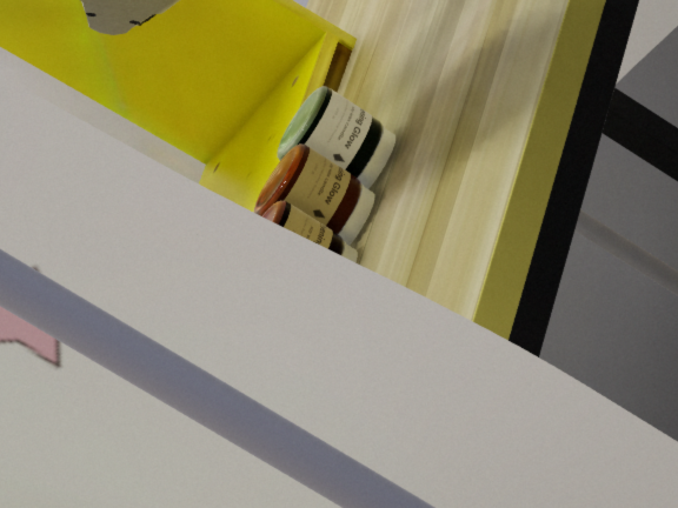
Please determine whether pixel column 632, row 368 is closer to the camera than pixel column 276, row 155.
no
Quick sanity check: pixel column 215, row 174 more than 1 metre out from the camera?
yes
If I drew a straight line from pixel column 610, row 132 to pixel column 276, row 155, how long would it be? Answer in a sentence.
The distance of pixel column 610, row 132 from pixel column 276, row 155 is about 0.45 metres.
Can you measure pixel column 113, row 6 to pixel column 655, row 184? Answer in a sentence.
Measured in 3D, the distance from pixel column 113, row 6 to pixel column 655, row 184 is 1.65 metres.
From this vantage point, how far off is pixel column 610, row 132? Answer in a sentence.
The depth of pixel column 610, row 132 is 2.66 metres.
Depth estimate for pixel column 113, row 6, please. Answer in a sentence.
The camera depth at pixel column 113, row 6 is 1.98 metres.
Depth reading at pixel column 655, row 184? Answer in a sentence.
The camera depth at pixel column 655, row 184 is 3.54 metres.
how far away is pixel column 586, row 366 from the camera in this shot
Answer in a sentence.
From where the picture was taken, pixel column 586, row 366 is about 3.33 metres away.
